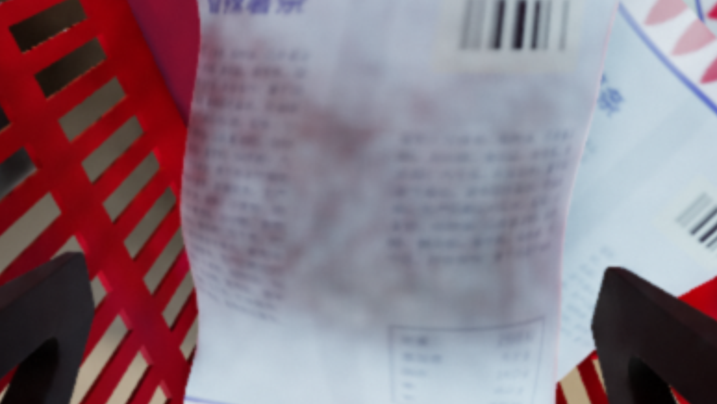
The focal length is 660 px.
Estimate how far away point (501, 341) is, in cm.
14.3
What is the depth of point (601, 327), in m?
0.113
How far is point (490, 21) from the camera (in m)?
0.136
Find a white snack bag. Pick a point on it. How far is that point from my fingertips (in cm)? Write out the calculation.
Where the fingertips would meet: at (341, 286), depth ≈ 11.7 cm
White snack bag: at (419, 125), depth ≈ 13.5 cm
Ahead = object depth − fingertip depth = 13.5 − 11.7 = 1.8 cm
Right of the fingertips ≈ 1.7 cm
Down from the fingertips ≈ -2.9 cm
Total distance = √(ahead² + right² + down²) = √(1.8² + 1.7² + (-2.9)²) = 3.8 cm
